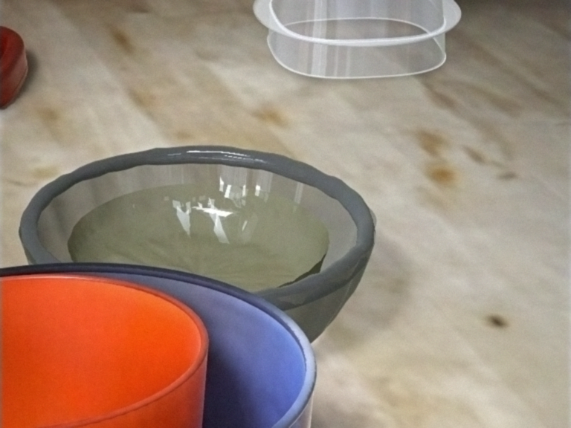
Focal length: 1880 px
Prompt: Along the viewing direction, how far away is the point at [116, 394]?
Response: approx. 40.0 cm

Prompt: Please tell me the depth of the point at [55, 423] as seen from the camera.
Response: approx. 40.5 cm

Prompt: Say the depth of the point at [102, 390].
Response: approx. 40.1 cm

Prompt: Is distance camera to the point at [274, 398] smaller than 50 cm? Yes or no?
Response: yes

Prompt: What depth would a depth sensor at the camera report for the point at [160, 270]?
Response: approx. 41.0 cm

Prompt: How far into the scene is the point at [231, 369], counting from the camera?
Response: approx. 40.4 cm

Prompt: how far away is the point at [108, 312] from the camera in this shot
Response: approx. 39.8 cm

